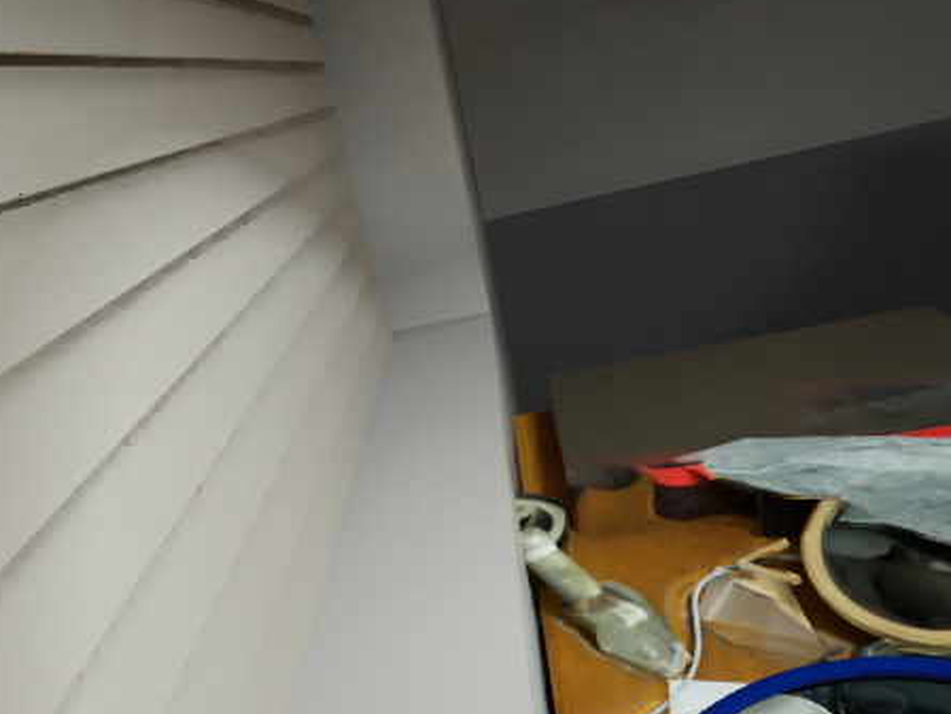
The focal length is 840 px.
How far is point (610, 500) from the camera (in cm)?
67.1
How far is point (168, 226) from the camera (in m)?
0.38
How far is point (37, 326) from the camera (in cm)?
25.5
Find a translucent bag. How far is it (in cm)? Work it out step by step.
Location: (720, 610)
Endpoints: (698, 601), (808, 621)
Size in pixels = √((808 − 698)² + (621 − 601)²) = 112 px
Physical size ≈ 6.9 cm
Depth = focal length × physical size ÷ size in pixels = 840 × 6.9 ÷ 112 = 51.8 cm
